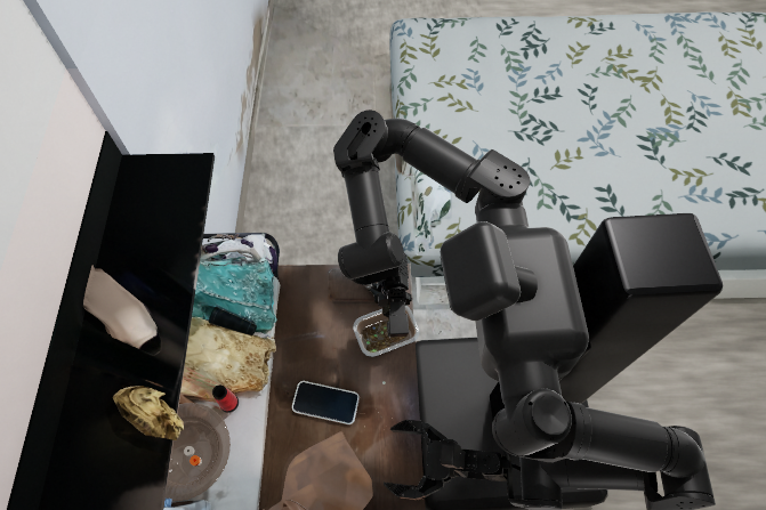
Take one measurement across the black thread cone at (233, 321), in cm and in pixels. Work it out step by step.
True size ≈ 11.7 cm
Endpoints: (211, 314), (256, 328)
Apparent size = √((256 − 211)² + (328 − 314)²) = 47 px
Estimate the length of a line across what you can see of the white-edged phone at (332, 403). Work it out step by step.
True size ≈ 16.1 cm
Endpoints: (294, 395), (357, 409)
Apparent size = √((357 − 294)² + (409 − 395)²) = 65 px
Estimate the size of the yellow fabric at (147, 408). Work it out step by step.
True size ≈ 14.7 cm
Endpoints: (124, 388), (179, 436)
Apparent size = √((179 − 124)² + (436 − 388)²) = 73 px
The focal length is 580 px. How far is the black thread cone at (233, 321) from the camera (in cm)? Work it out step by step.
Distance from the camera = focal length × true size / apparent size = 580 × 11.7 / 47 = 144.4 cm
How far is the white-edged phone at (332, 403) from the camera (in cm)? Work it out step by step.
Distance from the camera = focal length × true size / apparent size = 580 × 16.1 / 65 = 143.7 cm
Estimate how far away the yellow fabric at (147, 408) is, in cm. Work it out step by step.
Distance from the camera = focal length × true size / apparent size = 580 × 14.7 / 73 = 116.8 cm
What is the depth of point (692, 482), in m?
0.989
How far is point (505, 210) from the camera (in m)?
1.129
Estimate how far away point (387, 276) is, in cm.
125.9
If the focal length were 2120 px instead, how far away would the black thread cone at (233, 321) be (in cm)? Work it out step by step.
Distance from the camera = focal length × true size / apparent size = 2120 × 11.7 / 47 = 527.7 cm
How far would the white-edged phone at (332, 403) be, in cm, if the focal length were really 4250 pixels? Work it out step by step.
Distance from the camera = focal length × true size / apparent size = 4250 × 16.1 / 65 = 1052.7 cm
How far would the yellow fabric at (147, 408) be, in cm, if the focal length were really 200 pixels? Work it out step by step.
Distance from the camera = focal length × true size / apparent size = 200 × 14.7 / 73 = 40.3 cm
